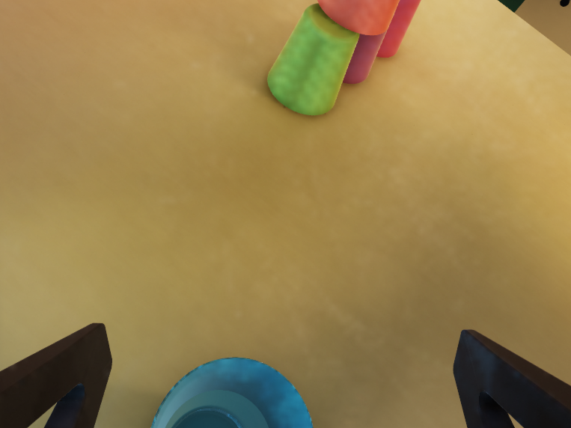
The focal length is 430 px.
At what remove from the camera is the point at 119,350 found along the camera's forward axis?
0.272m

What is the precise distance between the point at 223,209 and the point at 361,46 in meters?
0.235

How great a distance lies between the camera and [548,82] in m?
0.642

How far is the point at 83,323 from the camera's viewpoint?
0.273m

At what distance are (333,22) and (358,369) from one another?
294 millimetres

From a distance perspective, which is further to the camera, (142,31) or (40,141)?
(142,31)

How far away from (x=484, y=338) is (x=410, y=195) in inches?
13.30

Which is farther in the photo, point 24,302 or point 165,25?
point 165,25

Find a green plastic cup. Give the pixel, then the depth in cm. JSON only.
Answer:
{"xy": [318, 60], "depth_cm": 39.0}

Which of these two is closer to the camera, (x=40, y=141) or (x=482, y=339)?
(x=482, y=339)

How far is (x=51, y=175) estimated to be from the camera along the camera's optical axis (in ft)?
1.040

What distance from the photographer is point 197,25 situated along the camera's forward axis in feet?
1.489

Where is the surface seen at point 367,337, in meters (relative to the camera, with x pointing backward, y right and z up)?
(-0.332, 0.063, -0.095)

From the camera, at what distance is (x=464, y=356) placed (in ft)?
0.349

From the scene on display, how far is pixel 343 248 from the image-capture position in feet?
1.206

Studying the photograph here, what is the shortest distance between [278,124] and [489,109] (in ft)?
0.991

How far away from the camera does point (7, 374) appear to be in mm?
79

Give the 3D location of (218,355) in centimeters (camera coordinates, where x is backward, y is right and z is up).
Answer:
(-29.0, -4.4, -9.4)
